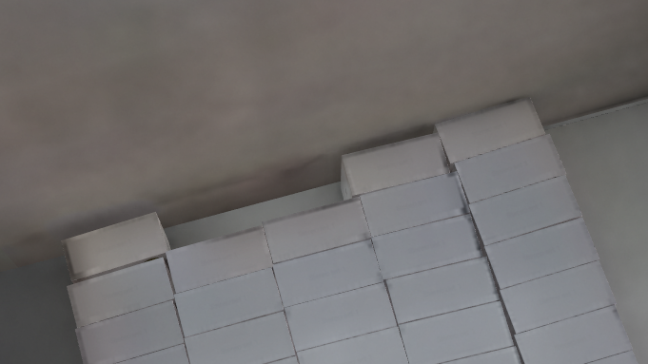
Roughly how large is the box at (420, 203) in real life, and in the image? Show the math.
Actual size ~ 10.2 cm
Edge pixels: (365, 217), (464, 192)
Size in pixels = sqrt((464 - 365)**2 + (217 - 192)**2) = 102 px
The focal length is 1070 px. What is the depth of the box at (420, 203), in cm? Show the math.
Depth = focal length * actual size / size in pixels = 1070 * 10.2 / 102 = 107.0 cm
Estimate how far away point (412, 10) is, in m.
0.882
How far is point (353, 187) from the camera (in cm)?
108.6
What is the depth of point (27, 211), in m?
1.058
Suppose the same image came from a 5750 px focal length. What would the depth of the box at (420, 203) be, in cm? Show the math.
Depth = focal length * actual size / size in pixels = 5750 * 10.2 / 102 = 575.0 cm
